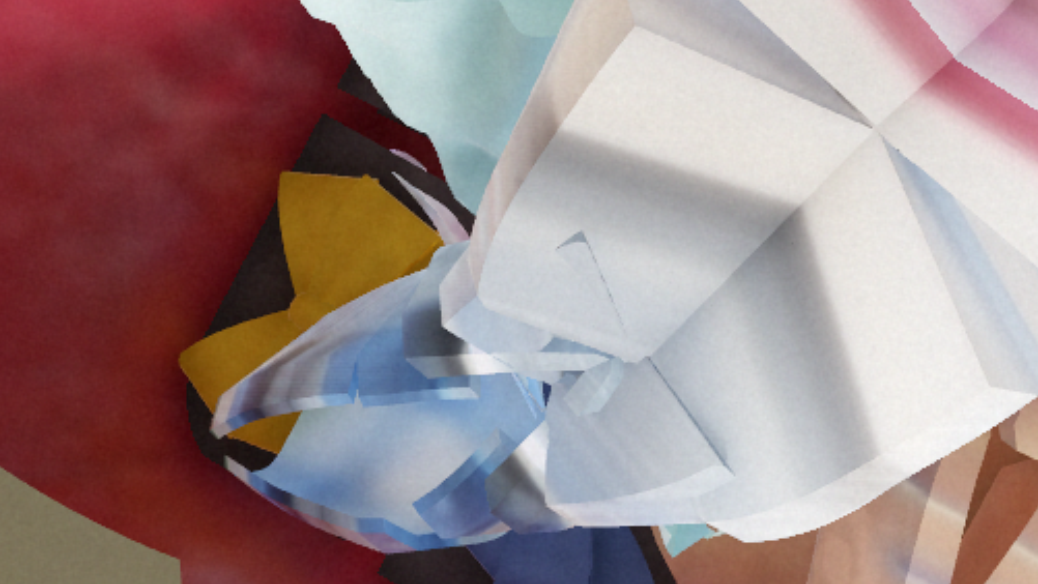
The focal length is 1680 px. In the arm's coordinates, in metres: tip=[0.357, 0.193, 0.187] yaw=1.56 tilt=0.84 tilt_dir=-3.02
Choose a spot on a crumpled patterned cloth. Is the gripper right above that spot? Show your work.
Crumpled patterned cloth: at (891, 48)
Going straight down, the gripper lands at: (722, 477)
Error right in the picture ~ 0.027 m
Error up in the picture ~ 0.065 m
Picture right, in the arm's axes = (cos(yaw), sin(yaw)) = (cos(1.56), sin(1.56)) = (0.011, 1.000)
Picture up, in the arm's axes = (-sin(yaw), cos(yaw)) = (-1.000, 0.011)
Move = error right * picture right + error up * picture up = 0.027 * (0.011, 1.000) + 0.065 * (-1.000, 0.011) = (-0.065, 0.028) m
Target = tip + move = (0.357, 0.193) + (-0.065, 0.028) = (0.292, 0.221) m
Distance to move = sqrt((-0.065)**2 + 0.028**2) = 0.071 m
Lined up (within 0.02 m)? 0.071 >= 0.02, so no
